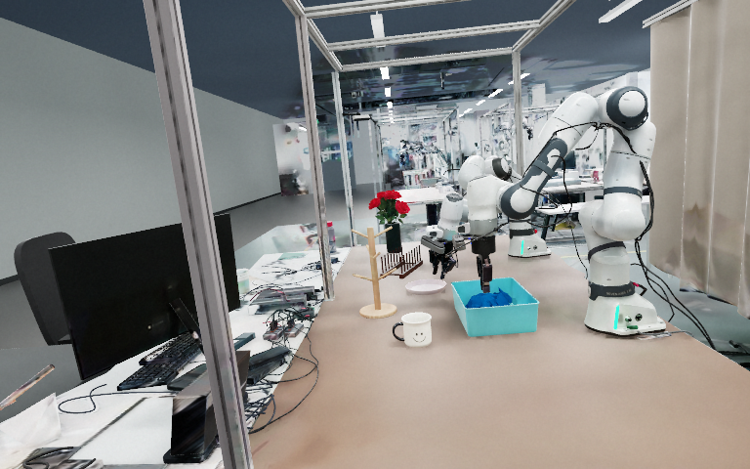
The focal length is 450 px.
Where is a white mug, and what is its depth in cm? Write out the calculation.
Position in the image: (413, 325)
Endpoints: (412, 312), (412, 347)
Span in pixels = 347 − 312 = 35 px
True span ≈ 11.9 cm
Distance from the camera = focal length × true span / span in pixels = 450 × 11.9 / 35 = 153.0 cm
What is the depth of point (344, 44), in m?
2.42
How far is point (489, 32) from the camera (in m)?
2.37
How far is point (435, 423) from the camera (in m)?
1.01
